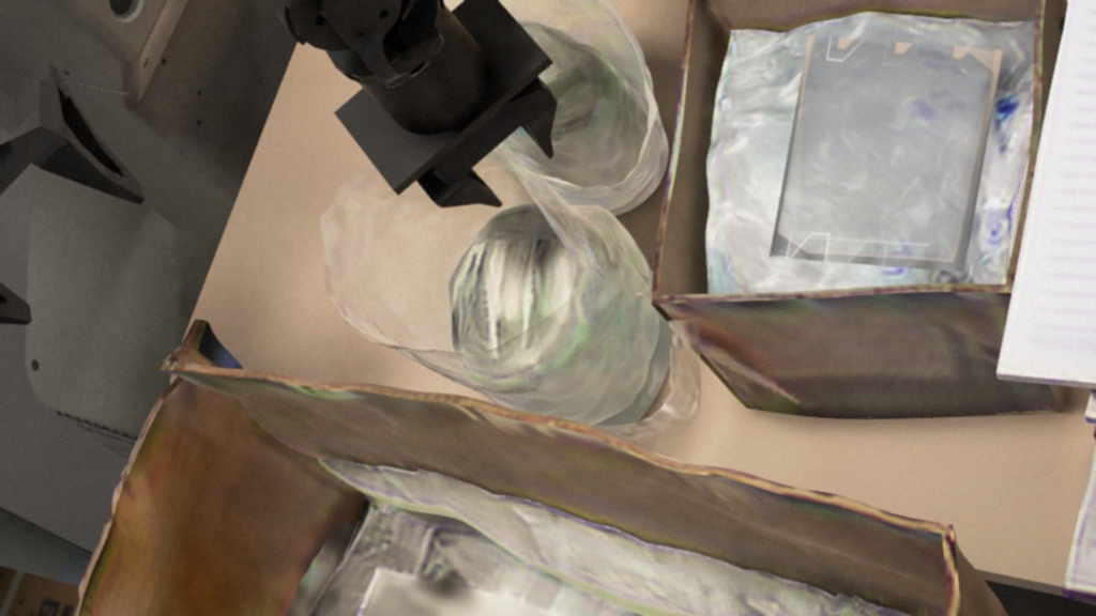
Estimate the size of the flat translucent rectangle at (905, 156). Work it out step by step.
Real span ≈ 10.0 cm
Edges: (790, 137), (982, 170)
Span in the image = √((982 − 790)² + (170 − 137)²) = 195 px
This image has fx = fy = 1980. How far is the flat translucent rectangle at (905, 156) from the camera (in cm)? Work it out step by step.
Depth = focal length × real span ÷ span in the image = 1980 × 10.0 ÷ 195 = 101.5 cm
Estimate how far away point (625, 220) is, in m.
1.22
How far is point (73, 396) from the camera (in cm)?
181.2
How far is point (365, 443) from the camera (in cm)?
115.3
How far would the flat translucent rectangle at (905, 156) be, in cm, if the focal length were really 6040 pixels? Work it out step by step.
Depth = focal length × real span ÷ span in the image = 6040 × 10.0 ÷ 195 = 309.7 cm
